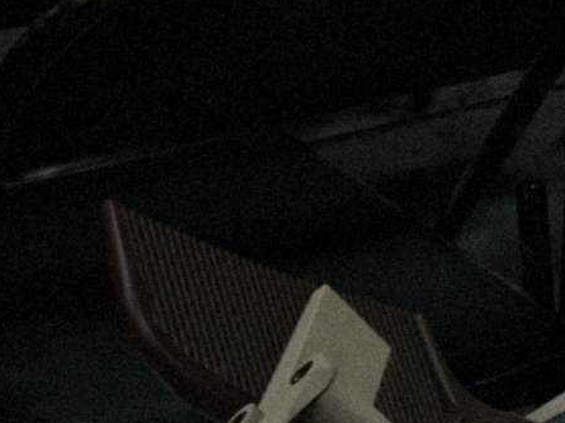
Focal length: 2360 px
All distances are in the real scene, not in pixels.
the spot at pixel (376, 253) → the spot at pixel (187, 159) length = 0.20 m.
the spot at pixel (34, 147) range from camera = 1.30 m.
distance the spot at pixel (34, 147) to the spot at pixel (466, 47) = 0.29 m.
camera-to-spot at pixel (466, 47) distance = 1.45 m.
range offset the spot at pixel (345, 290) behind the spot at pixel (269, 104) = 0.21 m.
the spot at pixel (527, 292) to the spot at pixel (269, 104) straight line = 0.30 m.
